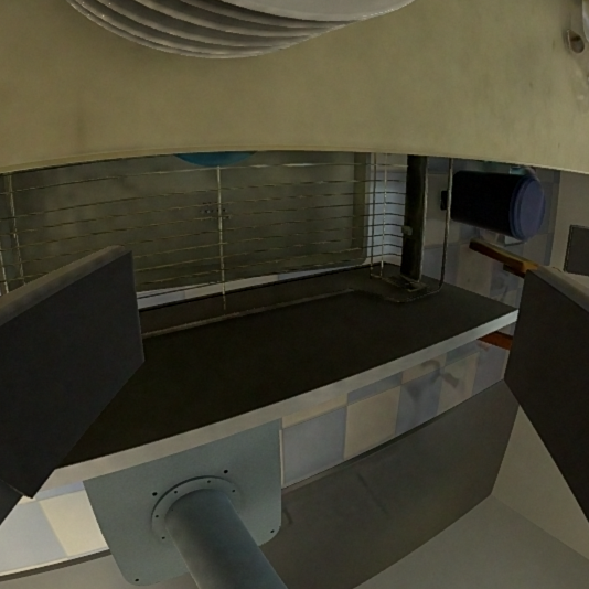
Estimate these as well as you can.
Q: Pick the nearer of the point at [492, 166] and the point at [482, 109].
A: The point at [482, 109].
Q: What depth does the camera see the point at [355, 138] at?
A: 30.3 centimetres.
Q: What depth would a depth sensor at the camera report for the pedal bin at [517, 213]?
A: 137.9 centimetres.
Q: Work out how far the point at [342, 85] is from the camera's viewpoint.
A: 28.5 centimetres.
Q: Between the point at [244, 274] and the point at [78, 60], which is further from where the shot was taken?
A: The point at [244, 274].
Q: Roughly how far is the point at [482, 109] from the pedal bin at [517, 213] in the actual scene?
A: 118.8 centimetres.
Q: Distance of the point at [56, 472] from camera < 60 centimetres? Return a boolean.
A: True
